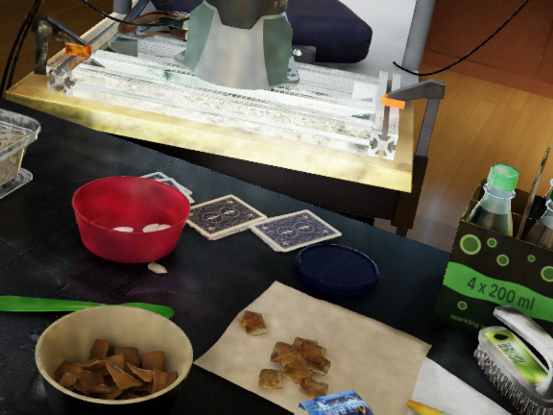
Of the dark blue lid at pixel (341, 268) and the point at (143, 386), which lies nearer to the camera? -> point at (143, 386)
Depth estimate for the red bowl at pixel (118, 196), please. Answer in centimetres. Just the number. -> 91.2
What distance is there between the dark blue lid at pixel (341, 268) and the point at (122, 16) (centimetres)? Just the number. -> 91.2
